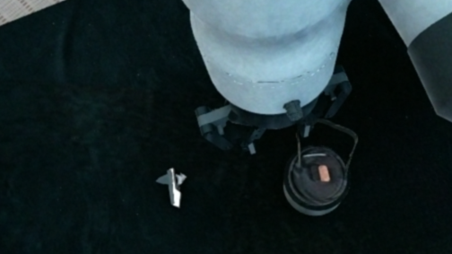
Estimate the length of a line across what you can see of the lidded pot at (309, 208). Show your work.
Physical size ~ 8.6 cm
Opposite edges: (289, 158), (350, 177)
Size in the image = sqrt((350 - 289)**2 + (177 - 158)**2) = 64 px
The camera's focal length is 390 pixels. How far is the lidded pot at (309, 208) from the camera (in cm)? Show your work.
Depth = focal length * physical size / size in the image = 390 * 8.6 / 64 = 52.4 cm
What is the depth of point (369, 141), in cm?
60.5
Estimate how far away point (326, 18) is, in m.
0.176
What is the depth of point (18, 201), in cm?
57.7
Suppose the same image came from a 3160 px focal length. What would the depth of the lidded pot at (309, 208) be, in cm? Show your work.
Depth = focal length * physical size / size in the image = 3160 * 8.6 / 64 = 424.6 cm
